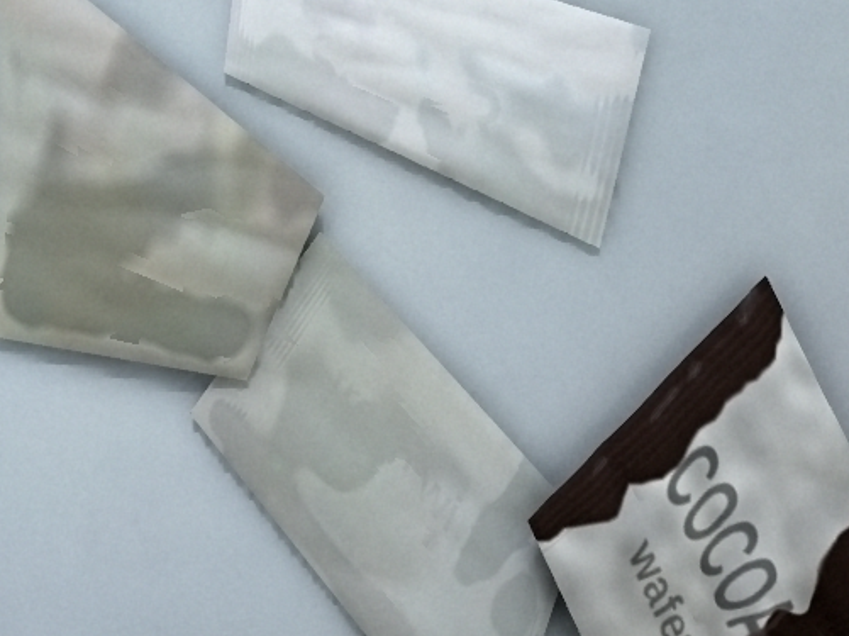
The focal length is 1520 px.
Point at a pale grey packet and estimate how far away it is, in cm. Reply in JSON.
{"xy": [314, 443], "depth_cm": 44.8}
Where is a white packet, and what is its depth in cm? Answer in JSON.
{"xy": [431, 44], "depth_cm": 46.9}
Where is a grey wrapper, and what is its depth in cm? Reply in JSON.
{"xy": [105, 260], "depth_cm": 45.0}
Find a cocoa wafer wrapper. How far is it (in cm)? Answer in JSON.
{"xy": [699, 621], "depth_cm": 43.8}
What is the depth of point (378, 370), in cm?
45.4
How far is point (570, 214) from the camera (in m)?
0.468
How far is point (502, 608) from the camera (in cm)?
44.9
